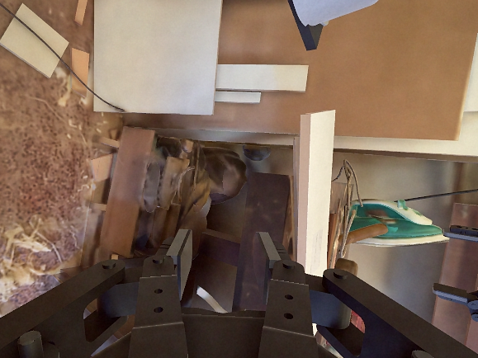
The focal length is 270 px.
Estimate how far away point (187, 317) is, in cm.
8.0
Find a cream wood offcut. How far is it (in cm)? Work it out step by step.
Pixel: (32, 47)
Edges: (22, 60), (38, 38)
Size in pixels = sqrt((38 - 22)^2 + (60 - 38)^2) = 27 px
True size: about 8.5 cm
Distance from the camera = focal length * true size / size in pixels = 270 * 8.5 / 27 = 85.0 cm
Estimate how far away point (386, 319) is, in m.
0.080
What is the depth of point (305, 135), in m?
0.393
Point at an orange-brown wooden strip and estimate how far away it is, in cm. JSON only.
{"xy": [79, 11], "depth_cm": 90.4}
